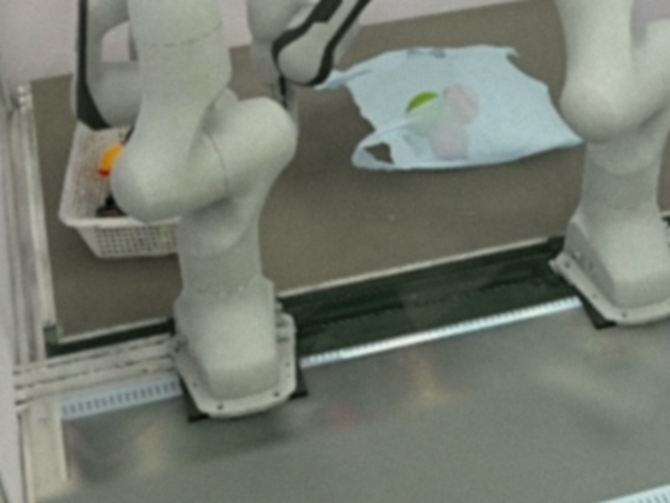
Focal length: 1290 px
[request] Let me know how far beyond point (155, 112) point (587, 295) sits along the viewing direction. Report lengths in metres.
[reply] 0.33
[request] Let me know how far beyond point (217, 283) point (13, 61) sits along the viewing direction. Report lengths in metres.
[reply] 0.67
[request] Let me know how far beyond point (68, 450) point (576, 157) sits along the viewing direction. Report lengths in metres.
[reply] 0.43
